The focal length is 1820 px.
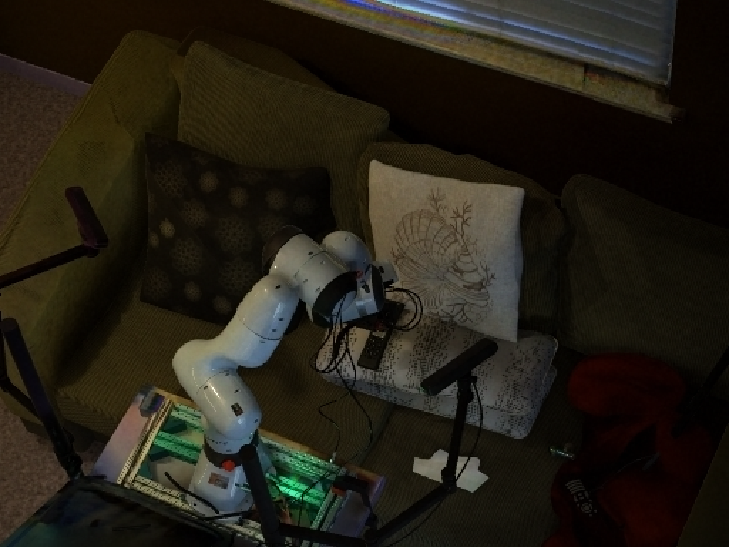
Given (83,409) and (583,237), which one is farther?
(83,409)

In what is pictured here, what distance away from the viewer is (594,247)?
4378 mm

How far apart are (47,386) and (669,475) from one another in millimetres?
1604

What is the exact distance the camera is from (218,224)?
465.9cm

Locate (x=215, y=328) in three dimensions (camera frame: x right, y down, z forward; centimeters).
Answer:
(-39.1, 14.4, 478.5)

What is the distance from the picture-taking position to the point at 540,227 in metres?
4.372

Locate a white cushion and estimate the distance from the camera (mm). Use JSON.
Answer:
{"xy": [427, 238], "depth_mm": 4445}

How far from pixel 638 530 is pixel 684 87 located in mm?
1061

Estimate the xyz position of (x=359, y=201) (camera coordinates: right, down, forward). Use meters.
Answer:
(-0.013, -0.184, 4.672)

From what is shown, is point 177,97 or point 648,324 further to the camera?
point 177,97

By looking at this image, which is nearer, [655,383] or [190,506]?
[190,506]

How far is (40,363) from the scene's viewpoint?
15.153ft

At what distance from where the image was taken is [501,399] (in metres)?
4.434

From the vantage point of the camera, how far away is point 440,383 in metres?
3.579

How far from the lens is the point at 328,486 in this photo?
412.3 centimetres

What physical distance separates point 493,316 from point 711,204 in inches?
26.87

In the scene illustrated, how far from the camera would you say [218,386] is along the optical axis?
382.7cm

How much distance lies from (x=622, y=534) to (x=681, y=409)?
0.375 meters

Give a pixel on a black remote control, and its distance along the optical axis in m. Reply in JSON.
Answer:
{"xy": [375, 353], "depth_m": 4.515}
